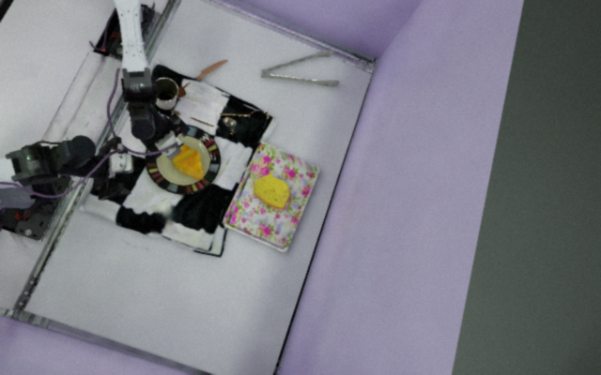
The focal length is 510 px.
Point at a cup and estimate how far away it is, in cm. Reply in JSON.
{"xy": [172, 90], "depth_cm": 158.2}
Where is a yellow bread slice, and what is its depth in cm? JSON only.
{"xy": [269, 187], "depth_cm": 157.8}
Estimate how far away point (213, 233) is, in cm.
151.4
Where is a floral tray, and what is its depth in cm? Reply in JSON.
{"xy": [266, 217], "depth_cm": 158.1}
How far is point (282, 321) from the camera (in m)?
1.51
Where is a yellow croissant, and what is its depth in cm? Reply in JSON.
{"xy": [184, 160], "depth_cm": 150.7}
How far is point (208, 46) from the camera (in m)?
1.69
